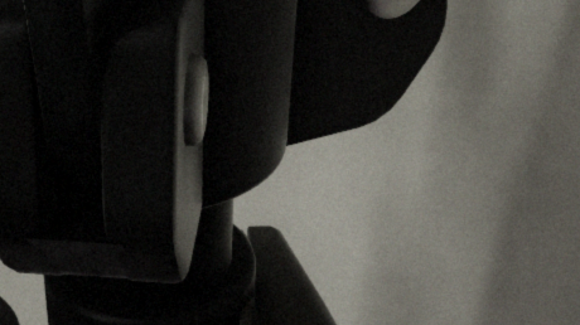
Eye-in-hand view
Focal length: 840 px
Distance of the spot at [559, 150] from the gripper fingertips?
about 8.1 cm

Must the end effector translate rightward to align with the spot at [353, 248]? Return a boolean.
true

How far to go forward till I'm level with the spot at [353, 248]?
about 5.6 cm

